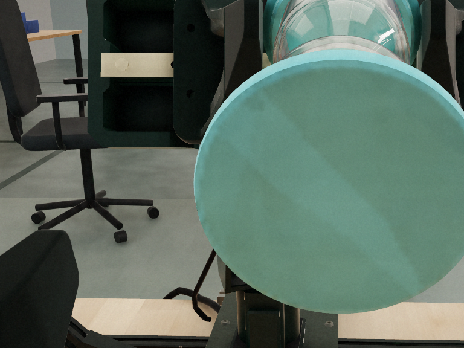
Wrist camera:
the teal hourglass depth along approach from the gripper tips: 0.3 inches
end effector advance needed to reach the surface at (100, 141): 5.3 inches
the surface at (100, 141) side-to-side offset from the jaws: Left by 3.3 inches
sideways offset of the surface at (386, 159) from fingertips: Right by 0.3 inches
